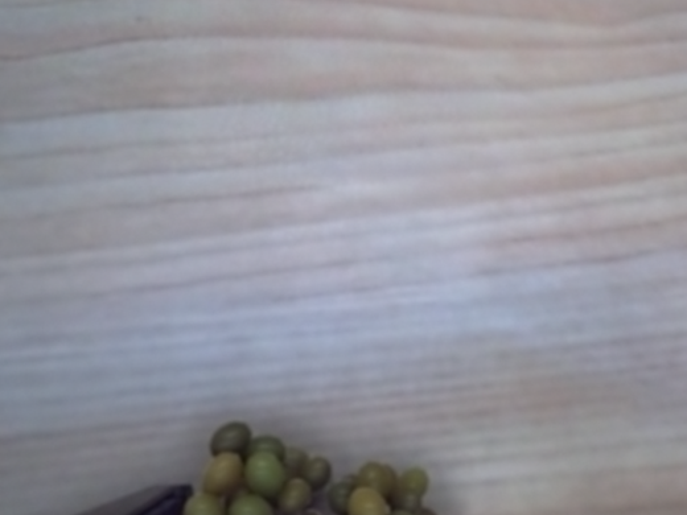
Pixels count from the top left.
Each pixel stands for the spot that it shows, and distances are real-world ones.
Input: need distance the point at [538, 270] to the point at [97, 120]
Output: 8.2 cm
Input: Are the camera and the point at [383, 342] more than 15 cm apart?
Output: No
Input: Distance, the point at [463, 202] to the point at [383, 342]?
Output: 3.2 cm
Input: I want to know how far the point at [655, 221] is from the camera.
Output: 11.6 cm
